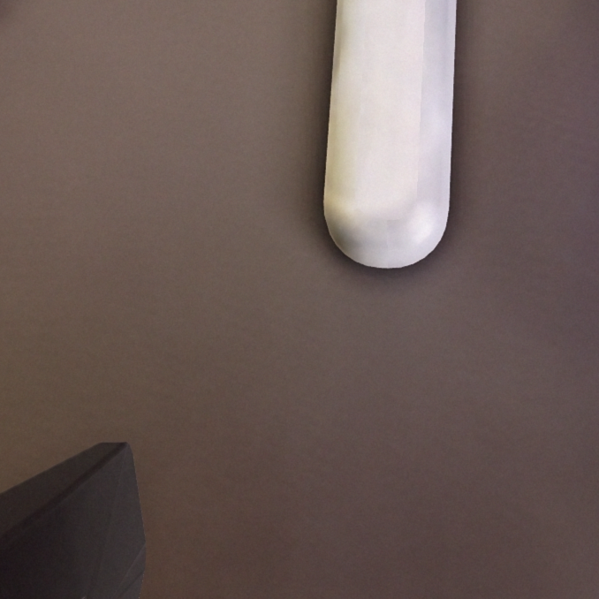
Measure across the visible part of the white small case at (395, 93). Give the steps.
True span ~ 2.3 cm
Edge pixels: (331, 91), (453, 95)
Span in pixels = sqrt((453 - 331)**2 + (95 - 91)**2) = 122 px
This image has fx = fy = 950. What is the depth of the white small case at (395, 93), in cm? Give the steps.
Distance from the camera = focal length * true span / span in pixels = 950 * 2.3 / 122 = 17.9 cm
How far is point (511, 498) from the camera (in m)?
0.17
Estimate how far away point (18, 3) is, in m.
0.19
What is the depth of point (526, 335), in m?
0.18
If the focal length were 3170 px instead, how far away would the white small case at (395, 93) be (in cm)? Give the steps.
Distance from the camera = focal length * true span / span in pixels = 3170 * 2.3 / 122 = 59.8 cm
